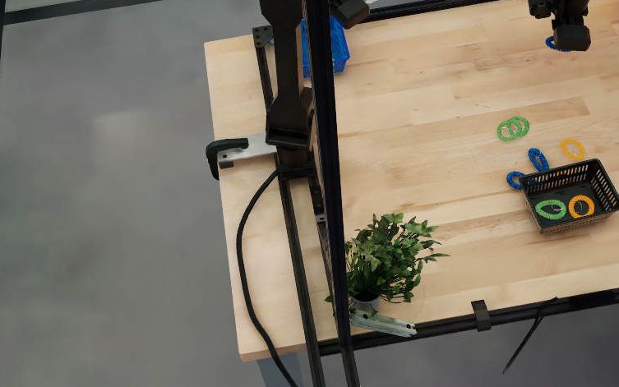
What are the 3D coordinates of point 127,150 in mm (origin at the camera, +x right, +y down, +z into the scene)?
(-619, -145, 2646)

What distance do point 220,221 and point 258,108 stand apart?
35.57 inches

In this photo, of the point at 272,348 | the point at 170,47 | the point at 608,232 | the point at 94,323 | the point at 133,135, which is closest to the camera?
the point at 272,348

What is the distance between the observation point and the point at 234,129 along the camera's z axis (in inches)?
62.86

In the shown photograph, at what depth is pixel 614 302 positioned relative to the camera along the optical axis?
135.0 centimetres

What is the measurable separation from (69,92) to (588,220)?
2.004 m

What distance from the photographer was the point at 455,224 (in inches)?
56.74

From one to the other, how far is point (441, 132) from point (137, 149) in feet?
4.528

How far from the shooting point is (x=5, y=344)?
2289mm

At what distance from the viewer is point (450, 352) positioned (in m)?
2.182

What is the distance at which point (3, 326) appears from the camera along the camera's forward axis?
2.322 meters

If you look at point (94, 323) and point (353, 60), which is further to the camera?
point (94, 323)

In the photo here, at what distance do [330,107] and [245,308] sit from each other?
2.209 feet

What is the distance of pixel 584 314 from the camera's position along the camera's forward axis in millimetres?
2215

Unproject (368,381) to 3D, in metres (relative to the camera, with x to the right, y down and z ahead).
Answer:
(0.163, 0.519, 2.153)

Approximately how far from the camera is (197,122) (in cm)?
269.2

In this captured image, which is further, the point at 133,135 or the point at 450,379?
the point at 133,135
